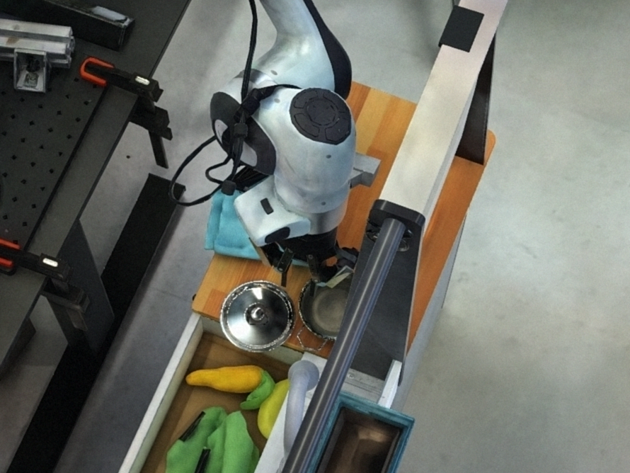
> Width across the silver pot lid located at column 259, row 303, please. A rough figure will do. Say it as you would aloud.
Ten centimetres
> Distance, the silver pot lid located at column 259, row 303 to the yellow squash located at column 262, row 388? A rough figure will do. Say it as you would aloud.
Eleven centimetres
